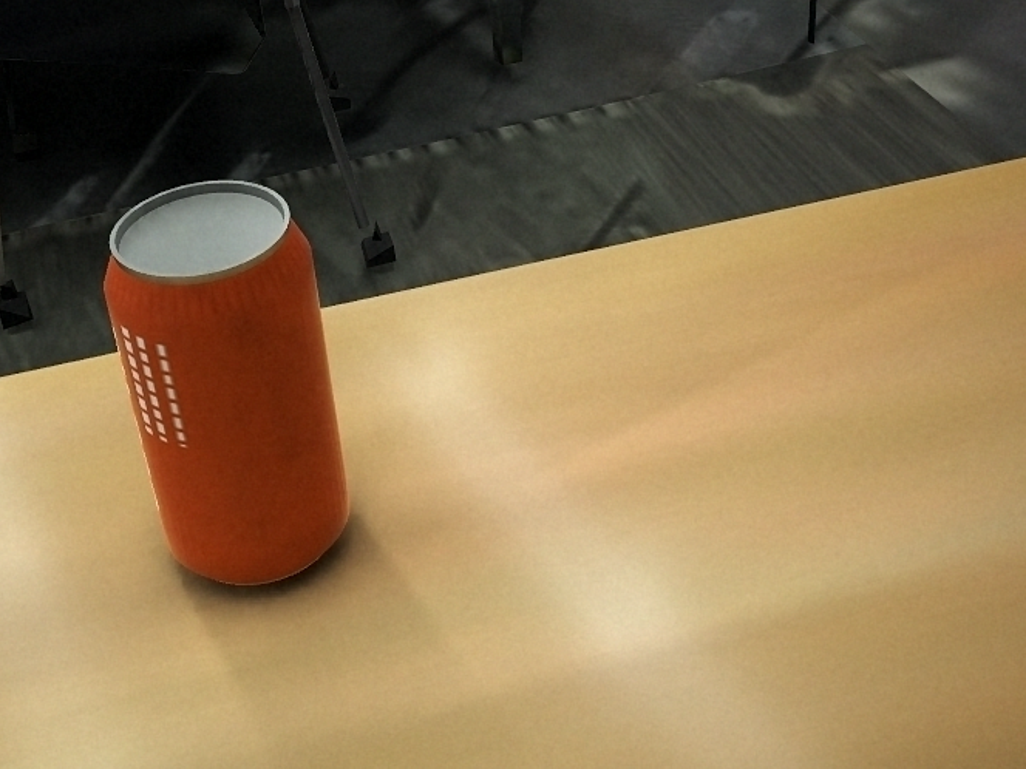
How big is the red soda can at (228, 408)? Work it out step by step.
True size ≈ 13.3 cm
Edges: (194, 183), (256, 585)
Size in pixels = sqrt((256 - 194)^2 + (585 - 183)^2) = 407 px
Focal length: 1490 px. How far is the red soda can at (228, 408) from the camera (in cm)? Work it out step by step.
Depth = focal length * true size / size in pixels = 1490 * 13.3 / 407 = 48.7 cm
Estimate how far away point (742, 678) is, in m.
0.450
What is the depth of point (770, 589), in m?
0.479
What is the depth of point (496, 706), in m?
0.450
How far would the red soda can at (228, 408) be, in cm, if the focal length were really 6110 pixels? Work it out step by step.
Depth = focal length * true size / size in pixels = 6110 * 13.3 / 407 = 199.7 cm
